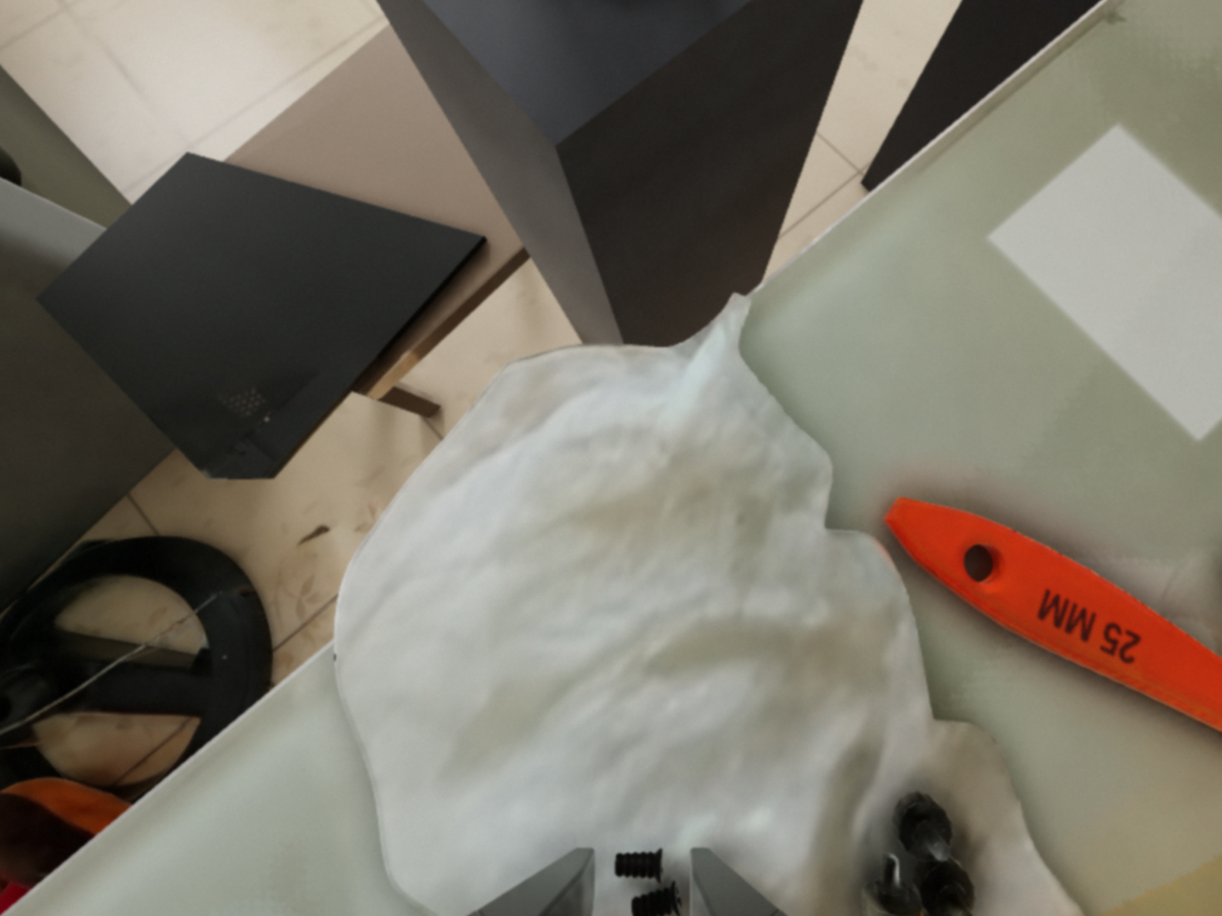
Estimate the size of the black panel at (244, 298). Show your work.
Actual size ≈ 27.4 cm
Edge pixels: (138, 405), (347, 196)
Size in pixels = √((347 - 138)² + (405 - 196)²) = 296 px
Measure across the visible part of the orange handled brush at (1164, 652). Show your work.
Actual size ≈ 1.7 cm
Edge pixels: (1142, 693), (1179, 628)
Size in pixels = √((1179 - 1142)² + (693 - 628)²) = 75 px
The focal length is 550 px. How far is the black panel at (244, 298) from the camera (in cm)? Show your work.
Distance from the camera = focal length · actual size / size in pixels = 550 · 27.4 / 296 = 50.9 cm
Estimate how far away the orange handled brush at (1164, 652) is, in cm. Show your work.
Distance from the camera = focal length · actual size / size in pixels = 550 · 1.7 / 75 = 12.5 cm
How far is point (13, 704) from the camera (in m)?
0.772
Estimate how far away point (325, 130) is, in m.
0.572
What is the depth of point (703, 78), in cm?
17.9
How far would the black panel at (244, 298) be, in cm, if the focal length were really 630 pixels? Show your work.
Distance from the camera = focal length · actual size / size in pixels = 630 · 27.4 / 296 = 58.3 cm
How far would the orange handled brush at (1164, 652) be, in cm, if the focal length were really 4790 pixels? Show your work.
Distance from the camera = focal length · actual size / size in pixels = 4790 · 1.7 / 75 = 108.6 cm
